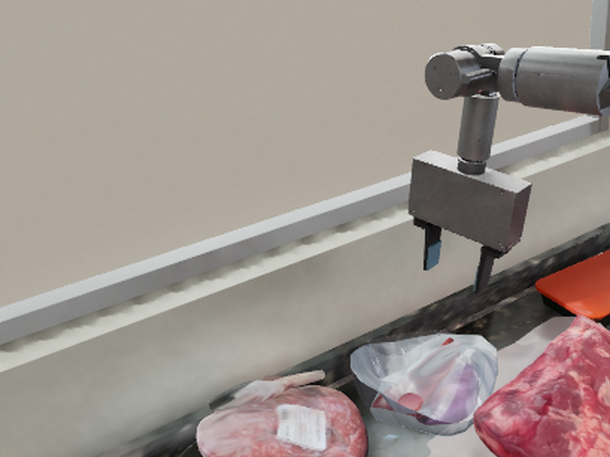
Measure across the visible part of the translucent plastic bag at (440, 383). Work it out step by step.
Real size: about 20.5 cm
Endpoints: (354, 383), (494, 383)
Size in the image = 494 - 354 = 140 px
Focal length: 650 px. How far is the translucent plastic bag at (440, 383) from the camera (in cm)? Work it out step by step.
Depth = focal length * real size / size in the image = 650 * 20.5 / 140 = 95.2 cm
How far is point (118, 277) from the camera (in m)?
0.852
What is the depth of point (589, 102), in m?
0.620
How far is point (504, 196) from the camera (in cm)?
78.2
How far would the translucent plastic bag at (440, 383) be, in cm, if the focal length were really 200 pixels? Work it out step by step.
Depth = focal length * real size / size in the image = 200 * 20.5 / 140 = 29.3 cm
